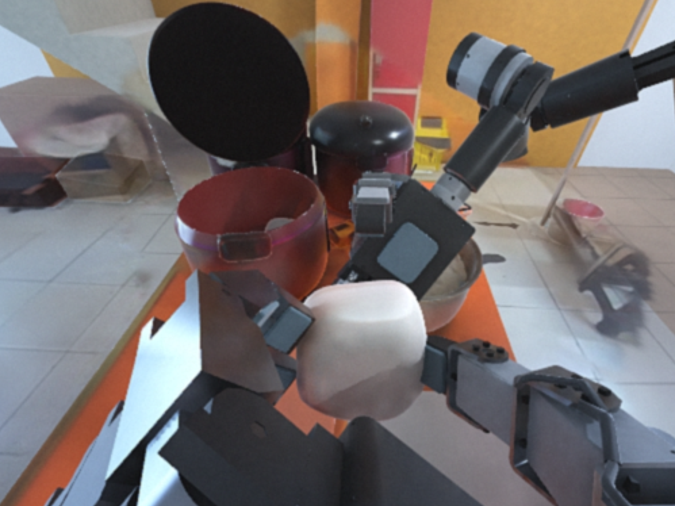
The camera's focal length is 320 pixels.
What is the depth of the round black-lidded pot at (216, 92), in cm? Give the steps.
Physical size ~ 26.0 cm
Edges: (178, 131), (279, 30)
Apparent size = sqrt((279 - 178)**2 + (131 - 30)**2) = 143 px
Depth = focal length * physical size / apparent size = 320 * 26.0 / 143 = 58.2 cm
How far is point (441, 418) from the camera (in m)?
0.47
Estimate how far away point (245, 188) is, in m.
0.69
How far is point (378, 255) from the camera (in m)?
0.38
